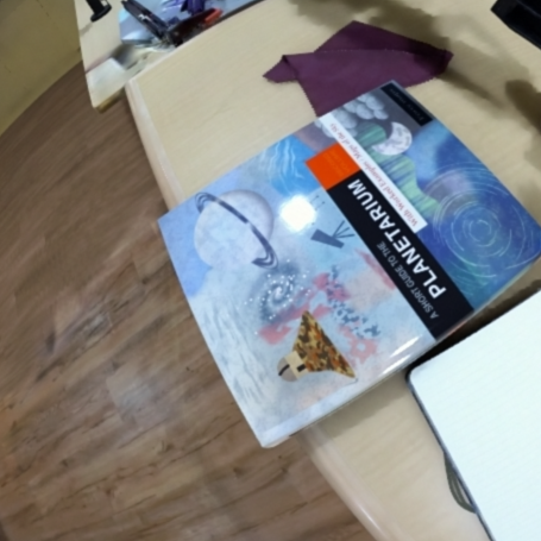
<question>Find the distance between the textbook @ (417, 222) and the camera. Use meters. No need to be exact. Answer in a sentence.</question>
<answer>That's 0.22 m.</answer>
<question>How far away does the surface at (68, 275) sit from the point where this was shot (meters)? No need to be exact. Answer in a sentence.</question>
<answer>That's 1.40 m.</answer>
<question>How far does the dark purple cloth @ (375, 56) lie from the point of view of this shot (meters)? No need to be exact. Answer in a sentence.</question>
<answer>The dark purple cloth @ (375, 56) sits about 0.30 m away.</answer>
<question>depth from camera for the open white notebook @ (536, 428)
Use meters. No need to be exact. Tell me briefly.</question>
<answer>Approximately 0.16 m.</answer>
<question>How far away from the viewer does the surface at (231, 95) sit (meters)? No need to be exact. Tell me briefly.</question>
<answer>0.35 m from the camera.</answer>
